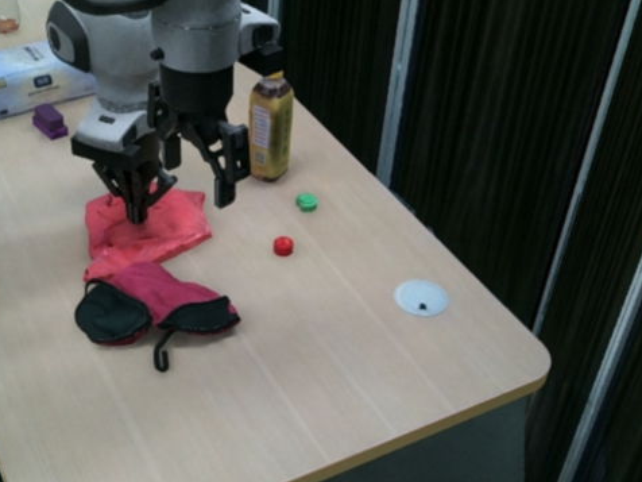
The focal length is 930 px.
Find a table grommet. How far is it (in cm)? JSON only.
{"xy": [421, 295], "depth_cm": 130.9}
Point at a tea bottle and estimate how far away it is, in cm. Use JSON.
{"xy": [273, 153], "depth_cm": 145.8}
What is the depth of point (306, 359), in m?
1.197
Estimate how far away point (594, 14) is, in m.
1.532
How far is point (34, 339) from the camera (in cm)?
119.3
